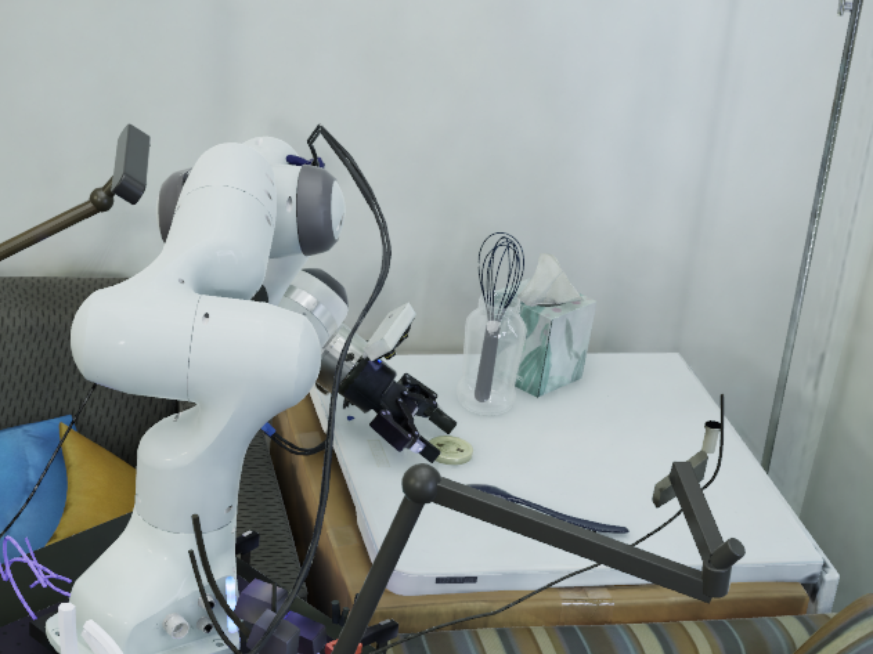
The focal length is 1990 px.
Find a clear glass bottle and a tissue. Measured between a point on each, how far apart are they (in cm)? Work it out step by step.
Clear glass bottle: at (493, 356), depth ≈ 286.0 cm
Tissue: at (545, 289), depth ≈ 294.4 cm
Difference across the image ≈ 13.5 cm
Depth difference = 294.4 - 286.0 = 8.4 cm
Straight-line distance = √(difference across the image² + depth difference²) = √(13.5² + 8.4²) = 15.9 cm
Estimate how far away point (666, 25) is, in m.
3.077
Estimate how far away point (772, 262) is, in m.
3.344
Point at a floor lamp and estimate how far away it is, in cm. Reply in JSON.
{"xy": [775, 415], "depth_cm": 308.3}
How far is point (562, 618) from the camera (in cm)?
259.6
